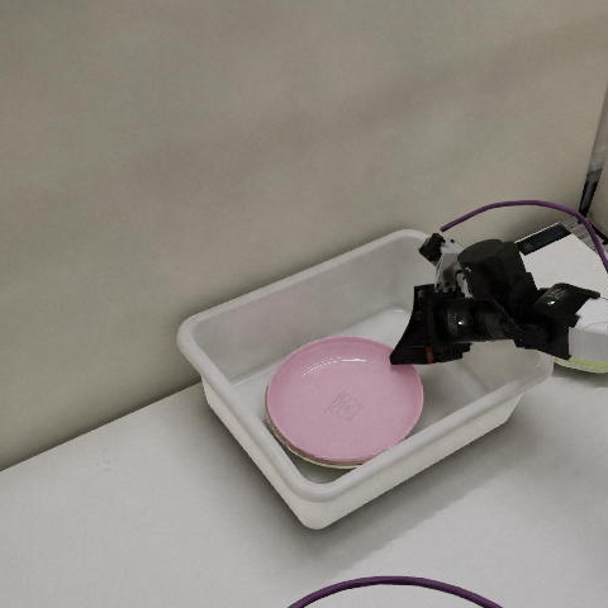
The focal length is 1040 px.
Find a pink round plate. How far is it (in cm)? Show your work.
Position in the image: (347, 414)
Edge pixels: (267, 398), (422, 398)
Size in pixels = 422 - 267 = 155 px
Actual size ≈ 19.8 cm
Depth = focal length * actual size / size in pixels = 1040 * 19.8 / 155 = 132.9 cm
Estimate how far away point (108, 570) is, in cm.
116.7
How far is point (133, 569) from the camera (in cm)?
117.3
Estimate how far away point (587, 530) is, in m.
1.303
